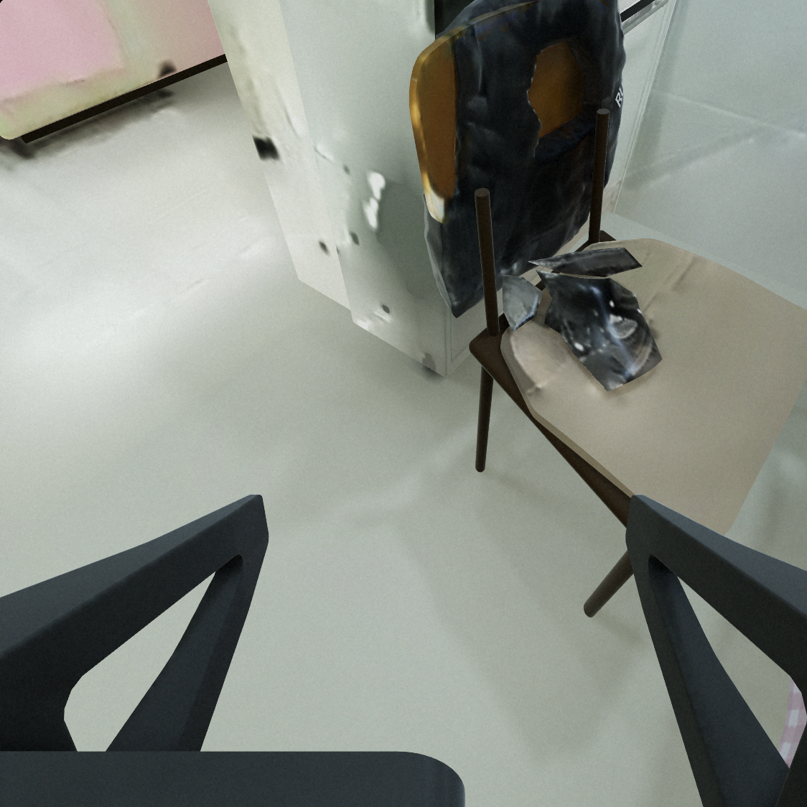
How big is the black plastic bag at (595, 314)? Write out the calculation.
Physical span ≈ 19.9 cm
Edge pixels: (557, 273), (648, 371)
Span in pixels = √((648 − 557)² + (371 − 273)²) = 134 px
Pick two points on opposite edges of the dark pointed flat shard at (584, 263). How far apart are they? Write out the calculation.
Physical span ≈ 13.7 cm
Edge pixels: (545, 267), (636, 260)
Span in pixels = √((636 − 545)² + (267 − 260)²) = 91 px
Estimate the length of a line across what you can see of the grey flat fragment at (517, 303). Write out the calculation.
Physical span ≈ 5.8 cm
Edge pixels: (502, 303), (539, 303)
Span in pixels = 539 − 502 = 37 px
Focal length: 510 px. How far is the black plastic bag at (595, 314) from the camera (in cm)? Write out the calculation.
Depth = focal length × physical span / span in pixels = 510 × 19.9 / 134 = 75.7 cm
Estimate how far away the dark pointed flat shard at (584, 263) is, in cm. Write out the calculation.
Depth = focal length × physical span / span in pixels = 510 × 13.7 / 91 = 76.8 cm
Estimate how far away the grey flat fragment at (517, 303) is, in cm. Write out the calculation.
Depth = focal length × physical span / span in pixels = 510 × 5.8 / 37 = 79.9 cm
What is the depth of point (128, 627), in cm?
7.7
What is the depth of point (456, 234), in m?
0.75
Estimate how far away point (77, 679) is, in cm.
6.7
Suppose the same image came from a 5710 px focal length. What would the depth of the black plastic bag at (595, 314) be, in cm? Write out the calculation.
Depth = focal length × physical span / span in pixels = 5710 × 19.9 / 134 = 848.0 cm
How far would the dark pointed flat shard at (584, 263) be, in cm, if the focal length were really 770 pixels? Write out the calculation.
Depth = focal length × physical span / span in pixels = 770 × 13.7 / 91 = 115.9 cm
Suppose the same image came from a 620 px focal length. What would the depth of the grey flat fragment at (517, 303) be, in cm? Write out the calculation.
Depth = focal length × physical span / span in pixels = 620 × 5.8 / 37 = 97.2 cm
